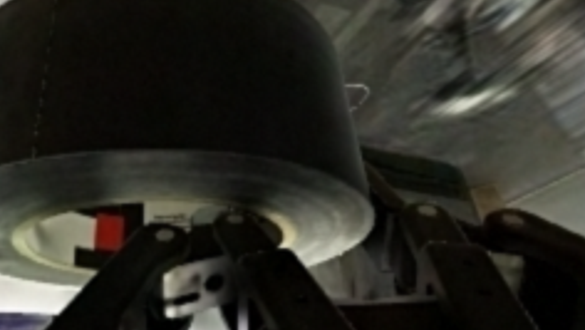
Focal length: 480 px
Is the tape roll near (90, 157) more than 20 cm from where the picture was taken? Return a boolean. false
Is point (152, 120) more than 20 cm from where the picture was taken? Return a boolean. false
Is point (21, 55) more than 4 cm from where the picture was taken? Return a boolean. true
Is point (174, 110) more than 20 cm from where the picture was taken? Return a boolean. false
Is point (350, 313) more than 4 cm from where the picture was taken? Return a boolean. true
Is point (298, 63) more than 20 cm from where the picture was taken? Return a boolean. false
